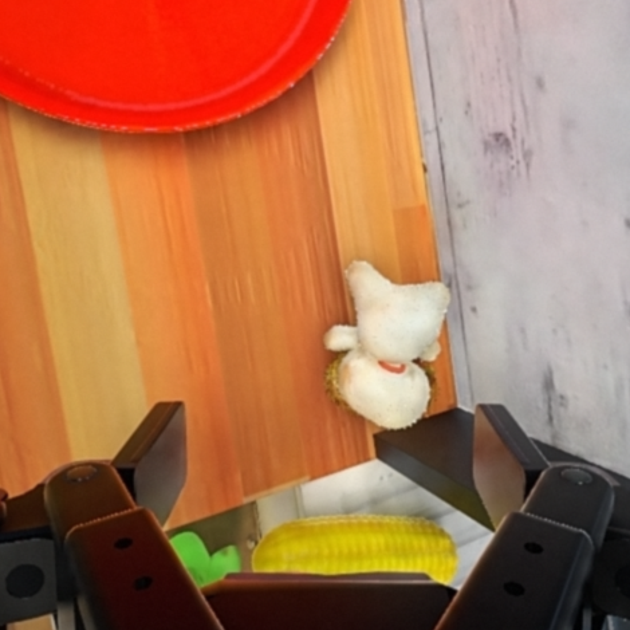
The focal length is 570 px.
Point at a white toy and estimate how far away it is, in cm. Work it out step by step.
Position in the image: (382, 345)
Endpoints: (366, 418), (402, 285)
Apparent size = √((402 - 366)² + (418 - 285)²) = 138 px
Physical size ≈ 5.6 cm
Distance from the camera = focal length · physical size / apparent size = 570 · 5.6 / 138 = 23.1 cm
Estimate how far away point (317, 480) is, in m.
0.250
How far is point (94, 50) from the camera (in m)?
0.211
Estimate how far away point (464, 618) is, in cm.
6.3
